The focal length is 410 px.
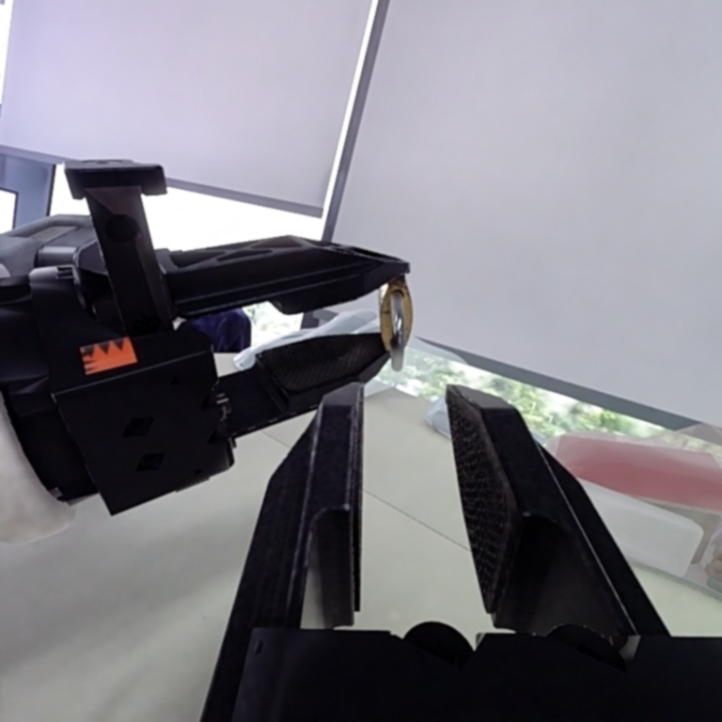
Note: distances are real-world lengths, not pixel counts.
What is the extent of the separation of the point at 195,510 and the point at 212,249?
21.4 cm

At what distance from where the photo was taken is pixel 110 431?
0.263 feet

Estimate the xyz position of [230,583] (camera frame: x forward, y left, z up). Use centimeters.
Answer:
(21.6, 6.9, -11.8)

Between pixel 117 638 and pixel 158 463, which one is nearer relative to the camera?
pixel 158 463

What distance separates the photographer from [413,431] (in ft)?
1.79

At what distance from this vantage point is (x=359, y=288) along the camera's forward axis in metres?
0.12

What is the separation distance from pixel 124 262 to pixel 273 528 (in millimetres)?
57

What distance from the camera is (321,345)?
147 mm

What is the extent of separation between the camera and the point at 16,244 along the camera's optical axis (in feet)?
0.39

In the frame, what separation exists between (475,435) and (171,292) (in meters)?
0.07

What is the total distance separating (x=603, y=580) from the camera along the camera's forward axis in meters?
0.05

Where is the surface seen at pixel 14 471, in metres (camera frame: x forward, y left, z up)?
(0.074, 0.063, -0.020)

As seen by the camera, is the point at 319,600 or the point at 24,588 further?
the point at 24,588

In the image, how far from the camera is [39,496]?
8.0 centimetres

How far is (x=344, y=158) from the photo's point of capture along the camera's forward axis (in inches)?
46.54

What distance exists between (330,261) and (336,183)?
3.903 feet

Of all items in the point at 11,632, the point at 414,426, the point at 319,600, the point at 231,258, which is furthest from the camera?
the point at 414,426

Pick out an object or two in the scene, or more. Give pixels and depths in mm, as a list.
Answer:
- brass padlock (390,320): 137 mm
